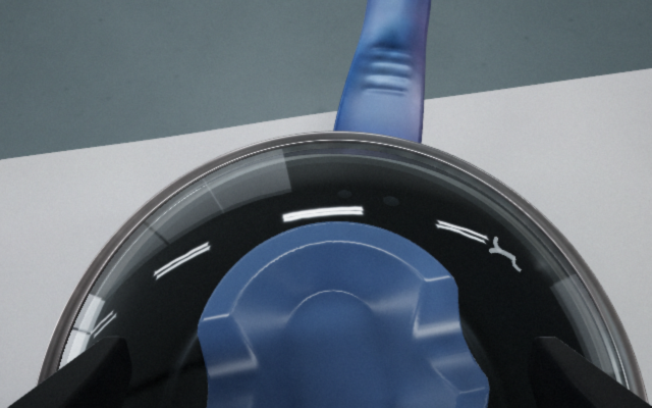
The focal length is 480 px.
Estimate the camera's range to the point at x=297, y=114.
1.25 metres.
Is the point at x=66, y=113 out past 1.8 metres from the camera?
No.
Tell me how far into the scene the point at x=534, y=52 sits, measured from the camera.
1.36 metres.
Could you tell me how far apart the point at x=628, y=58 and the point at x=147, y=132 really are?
1.34 metres.
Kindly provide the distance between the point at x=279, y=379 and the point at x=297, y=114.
1.18 metres.
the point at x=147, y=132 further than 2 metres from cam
No.
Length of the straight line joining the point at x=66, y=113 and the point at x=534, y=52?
1.29 metres.
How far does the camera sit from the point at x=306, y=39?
1.39 metres.
